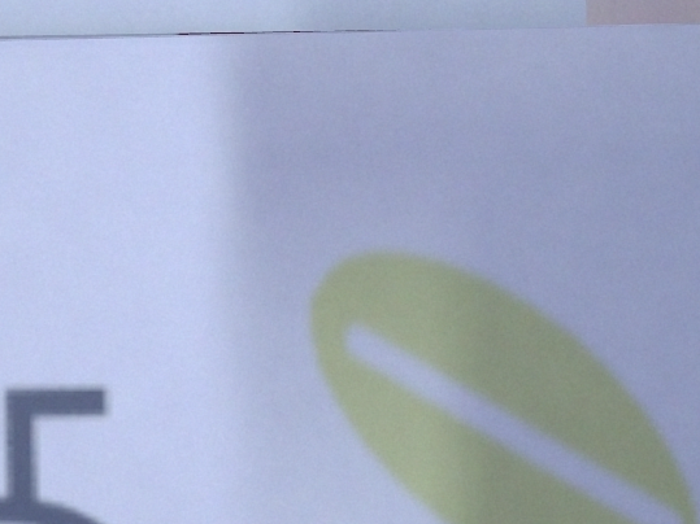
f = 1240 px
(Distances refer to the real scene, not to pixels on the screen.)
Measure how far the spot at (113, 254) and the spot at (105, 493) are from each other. About 1.8 cm
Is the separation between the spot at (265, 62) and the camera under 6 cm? No
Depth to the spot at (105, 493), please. About 9.0 cm
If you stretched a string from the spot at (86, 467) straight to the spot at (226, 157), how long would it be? About 2.5 cm
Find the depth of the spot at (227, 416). About 9.1 cm
